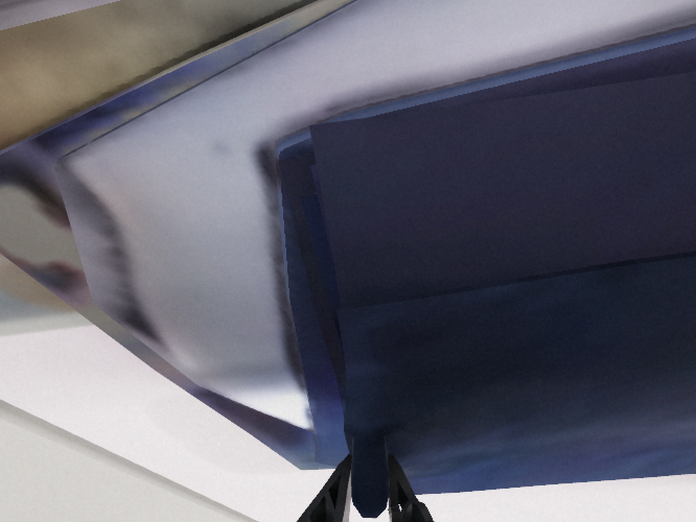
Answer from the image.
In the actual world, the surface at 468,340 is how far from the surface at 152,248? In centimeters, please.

Between the surface at 468,340 and the surface at 152,248, the distance is 6.7 cm.

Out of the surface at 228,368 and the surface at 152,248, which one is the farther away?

Of the surface at 228,368 and the surface at 152,248, the more distant from the viewpoint is the surface at 228,368.

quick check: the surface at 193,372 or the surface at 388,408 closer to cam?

Between the surface at 193,372 and the surface at 388,408, the one that comes first in depth is the surface at 388,408.

